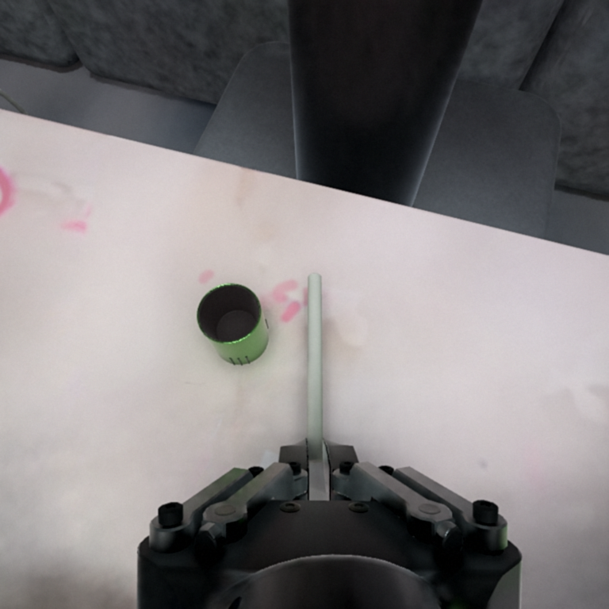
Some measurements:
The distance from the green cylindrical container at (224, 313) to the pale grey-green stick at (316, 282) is 2.4 inches.
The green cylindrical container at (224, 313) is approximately 1.3 inches in width.
